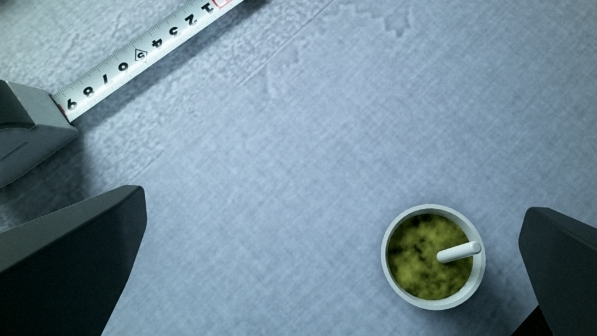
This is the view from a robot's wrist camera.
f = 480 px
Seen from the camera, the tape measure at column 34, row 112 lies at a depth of 0.204 meters.
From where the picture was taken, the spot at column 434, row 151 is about 0.224 meters away.
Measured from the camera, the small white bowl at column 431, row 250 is 0.195 meters away.
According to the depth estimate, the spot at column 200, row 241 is 0.216 meters from the camera.
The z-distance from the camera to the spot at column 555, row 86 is 0.230 meters.
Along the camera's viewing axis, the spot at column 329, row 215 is 0.218 meters out.
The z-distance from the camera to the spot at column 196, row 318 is 0.209 meters.
